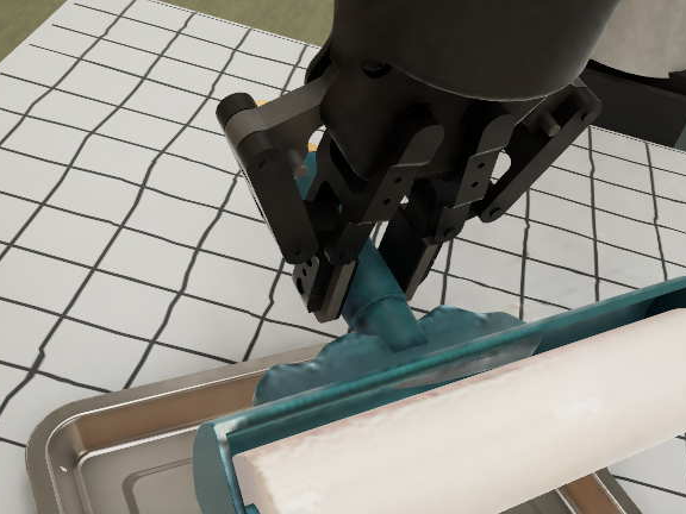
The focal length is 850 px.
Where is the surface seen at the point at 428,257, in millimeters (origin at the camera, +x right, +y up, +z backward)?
(32, 0, -317)

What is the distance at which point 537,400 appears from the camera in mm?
278

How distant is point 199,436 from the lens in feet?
0.85

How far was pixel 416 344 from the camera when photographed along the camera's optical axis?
30.6 cm

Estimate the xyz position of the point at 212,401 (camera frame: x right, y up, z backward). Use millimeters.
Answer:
(-61, -68, -400)

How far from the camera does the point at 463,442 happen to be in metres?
0.26

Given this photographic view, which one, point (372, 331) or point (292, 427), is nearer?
point (292, 427)

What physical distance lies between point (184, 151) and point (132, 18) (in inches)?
6.82

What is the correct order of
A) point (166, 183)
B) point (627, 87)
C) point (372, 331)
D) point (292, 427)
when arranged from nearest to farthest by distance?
point (292, 427), point (372, 331), point (166, 183), point (627, 87)

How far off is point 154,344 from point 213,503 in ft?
0.60

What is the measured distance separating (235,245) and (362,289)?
197 millimetres

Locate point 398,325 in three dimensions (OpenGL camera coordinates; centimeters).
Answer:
(2.0, -2.5, -30.7)

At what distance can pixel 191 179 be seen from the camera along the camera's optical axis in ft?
1.76

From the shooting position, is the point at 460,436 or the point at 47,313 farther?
the point at 47,313

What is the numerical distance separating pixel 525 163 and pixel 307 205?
78 mm

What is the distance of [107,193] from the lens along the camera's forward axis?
20.11 inches

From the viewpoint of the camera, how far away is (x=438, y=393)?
0.913ft

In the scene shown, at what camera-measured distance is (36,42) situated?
2.024ft

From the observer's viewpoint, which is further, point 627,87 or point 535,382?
point 627,87

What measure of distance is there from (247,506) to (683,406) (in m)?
0.16

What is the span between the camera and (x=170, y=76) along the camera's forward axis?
61.7cm

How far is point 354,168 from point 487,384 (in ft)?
0.28

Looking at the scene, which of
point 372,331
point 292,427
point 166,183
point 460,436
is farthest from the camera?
point 166,183
